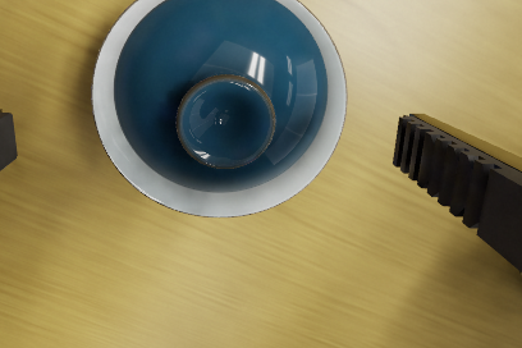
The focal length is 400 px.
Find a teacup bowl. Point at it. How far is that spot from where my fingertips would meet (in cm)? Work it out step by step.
Where the fingertips would meet: at (208, 137), depth ≈ 9.7 cm
Teacup bowl: at (294, 181), depth ≈ 14.2 cm
Ahead = object depth - fingertip depth = 14.2 - 9.7 = 4.5 cm
Right of the fingertips ≈ 3.0 cm
Down from the fingertips ≈ 1.7 cm
Total distance = sqrt(ahead^2 + right^2 + down^2) = sqrt(4.5^2 + 3.0^2 + 1.7^2) = 5.7 cm
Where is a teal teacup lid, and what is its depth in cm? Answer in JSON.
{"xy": [195, 65], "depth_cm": 11.7}
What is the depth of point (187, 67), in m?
0.117
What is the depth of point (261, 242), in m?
0.202
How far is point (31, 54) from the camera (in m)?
0.175
